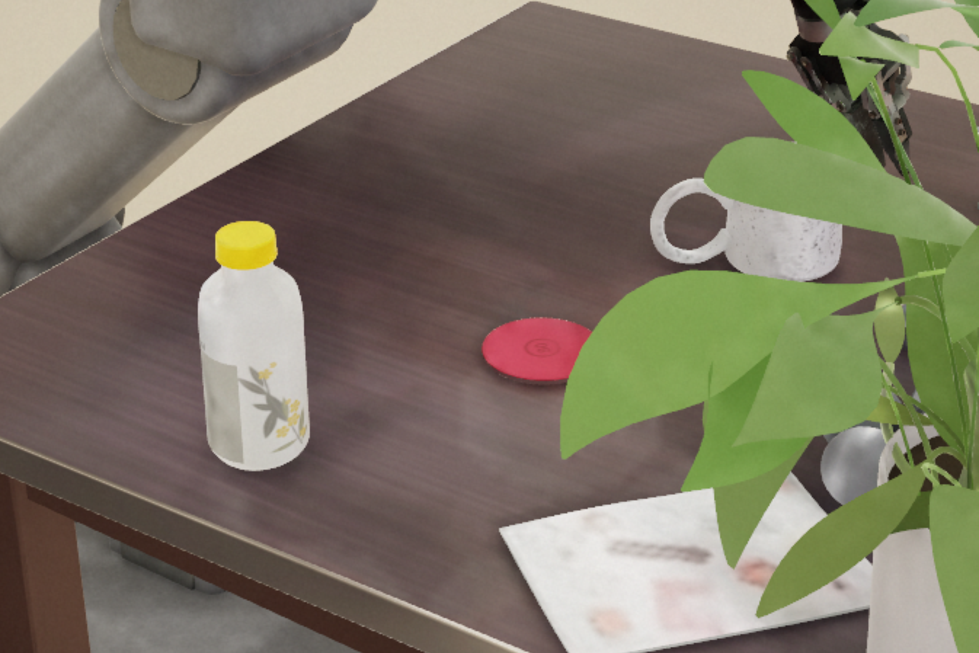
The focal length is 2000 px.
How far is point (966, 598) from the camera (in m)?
0.76
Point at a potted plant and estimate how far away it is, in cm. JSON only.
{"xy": [681, 355], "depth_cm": 84.2}
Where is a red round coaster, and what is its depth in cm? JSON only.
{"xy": [531, 354], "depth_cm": 147.0}
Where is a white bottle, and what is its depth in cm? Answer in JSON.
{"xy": [239, 343], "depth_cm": 129.5}
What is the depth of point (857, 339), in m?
0.86
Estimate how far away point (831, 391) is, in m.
0.81
